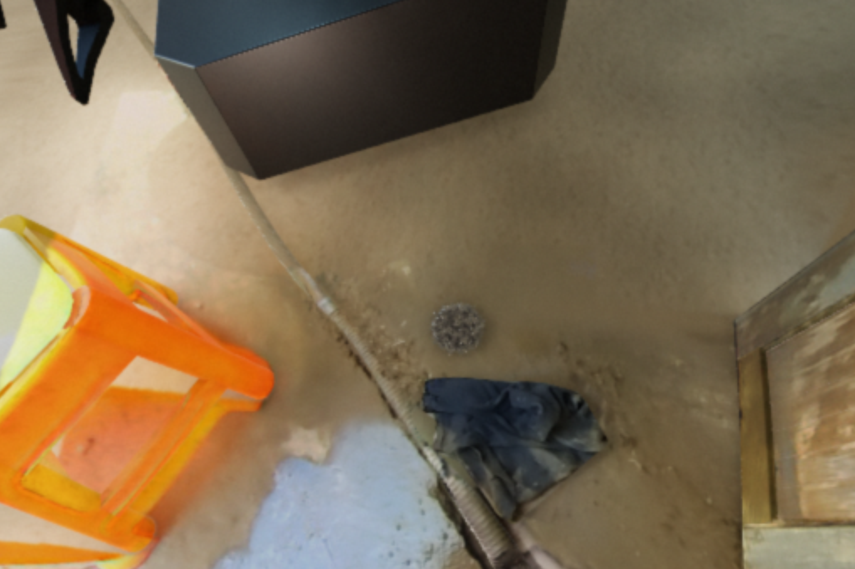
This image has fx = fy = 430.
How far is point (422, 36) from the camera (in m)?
0.599
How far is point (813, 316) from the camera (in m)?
0.420
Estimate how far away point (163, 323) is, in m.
0.470
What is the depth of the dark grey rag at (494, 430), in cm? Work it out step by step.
True size ≈ 14.7 cm
Edges: (458, 462), (548, 384)
Size in pixels = √((548 − 458)² + (462 − 384)²) = 119 px
Distance = focal length × true size ÷ size in pixels = 430 × 14.7 ÷ 119 = 53.1 cm
